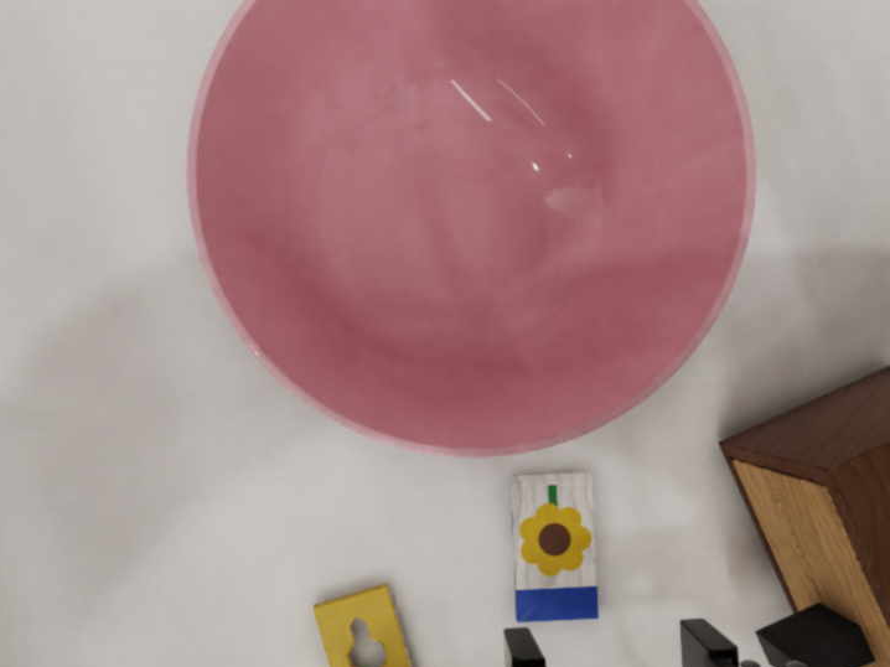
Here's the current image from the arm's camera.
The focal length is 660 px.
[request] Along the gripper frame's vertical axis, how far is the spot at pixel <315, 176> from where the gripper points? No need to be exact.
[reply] 0.14 m up
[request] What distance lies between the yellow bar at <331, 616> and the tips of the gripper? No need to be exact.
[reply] 0.10 m
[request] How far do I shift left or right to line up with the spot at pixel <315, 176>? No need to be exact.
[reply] 0.09 m left
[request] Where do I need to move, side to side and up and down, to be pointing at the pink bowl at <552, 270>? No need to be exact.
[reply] 0.00 m left; 0.11 m up
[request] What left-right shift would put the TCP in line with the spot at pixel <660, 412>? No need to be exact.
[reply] 0.04 m right
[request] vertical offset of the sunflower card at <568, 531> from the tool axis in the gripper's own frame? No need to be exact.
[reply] 0.02 m up
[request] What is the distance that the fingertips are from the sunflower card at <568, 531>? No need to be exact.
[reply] 0.07 m
